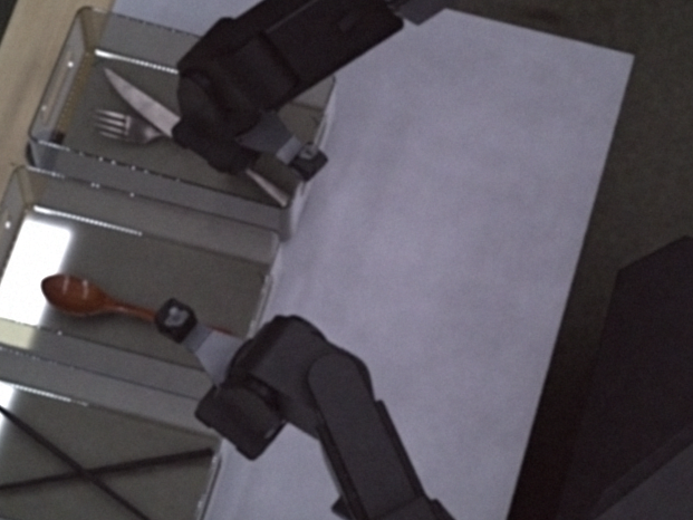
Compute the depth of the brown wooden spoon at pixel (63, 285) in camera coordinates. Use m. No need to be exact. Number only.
2.4
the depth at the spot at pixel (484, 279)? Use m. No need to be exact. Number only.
2.4
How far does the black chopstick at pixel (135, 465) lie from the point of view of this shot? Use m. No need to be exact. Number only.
2.3
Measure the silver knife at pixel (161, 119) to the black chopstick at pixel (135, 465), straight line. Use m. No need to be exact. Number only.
0.3
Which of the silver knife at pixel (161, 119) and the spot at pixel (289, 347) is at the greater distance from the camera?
silver knife at pixel (161, 119)
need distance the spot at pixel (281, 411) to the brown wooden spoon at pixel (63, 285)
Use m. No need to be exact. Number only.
0.4
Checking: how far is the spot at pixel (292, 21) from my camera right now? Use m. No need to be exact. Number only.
2.2
